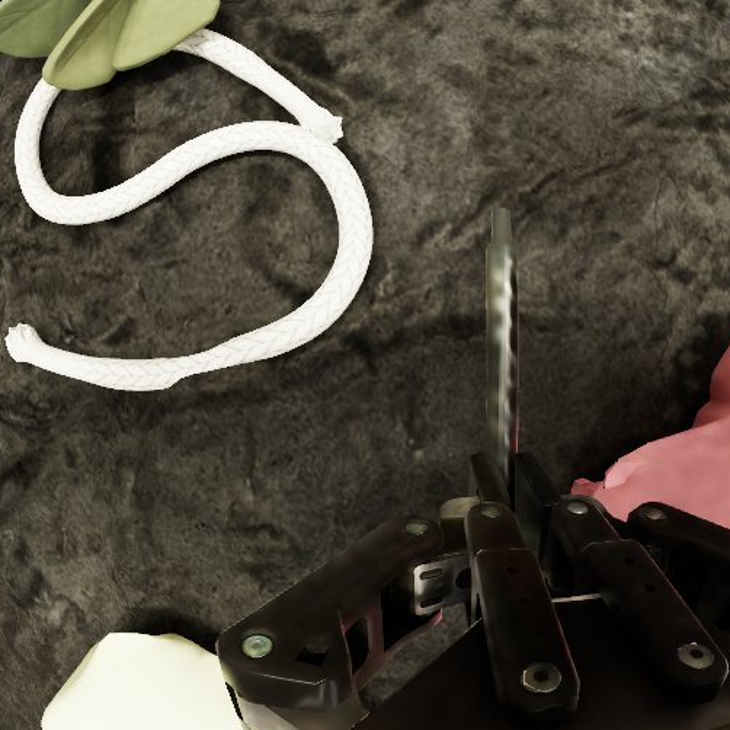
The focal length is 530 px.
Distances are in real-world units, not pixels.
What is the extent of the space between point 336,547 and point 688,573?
0.156 meters

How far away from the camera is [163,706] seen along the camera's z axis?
0.607 ft

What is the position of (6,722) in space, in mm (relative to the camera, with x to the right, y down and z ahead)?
(-261, 234, 251)

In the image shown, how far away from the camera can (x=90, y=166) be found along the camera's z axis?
229mm

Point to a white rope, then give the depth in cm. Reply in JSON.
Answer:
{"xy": [342, 278], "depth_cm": 21.0}

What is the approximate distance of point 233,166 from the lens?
0.227 meters

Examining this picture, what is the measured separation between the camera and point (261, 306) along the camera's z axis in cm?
22.4

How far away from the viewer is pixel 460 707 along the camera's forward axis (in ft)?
0.213

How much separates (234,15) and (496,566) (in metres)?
0.264

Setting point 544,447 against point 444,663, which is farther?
point 544,447

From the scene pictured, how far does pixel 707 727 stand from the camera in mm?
51

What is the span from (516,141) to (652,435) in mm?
146

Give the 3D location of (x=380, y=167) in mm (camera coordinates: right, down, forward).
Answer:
(5, -86, 221)

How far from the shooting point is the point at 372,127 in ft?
0.726

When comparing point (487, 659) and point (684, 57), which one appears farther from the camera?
point (684, 57)

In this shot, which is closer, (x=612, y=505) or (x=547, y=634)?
(x=547, y=634)

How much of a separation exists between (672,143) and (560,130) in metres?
0.056

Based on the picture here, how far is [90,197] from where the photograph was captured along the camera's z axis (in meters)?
0.220
